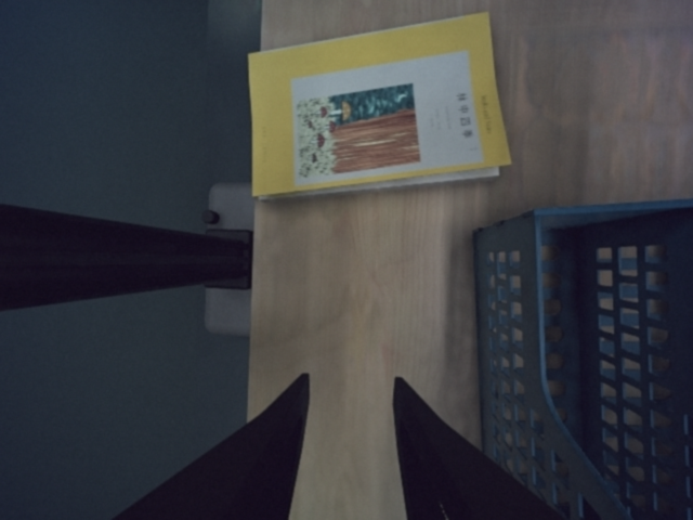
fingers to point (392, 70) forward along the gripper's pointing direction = 180 millimetres.
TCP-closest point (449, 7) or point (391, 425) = Point (391, 425).
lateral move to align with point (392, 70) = 33 millimetres right.
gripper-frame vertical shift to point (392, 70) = 182 millimetres up.
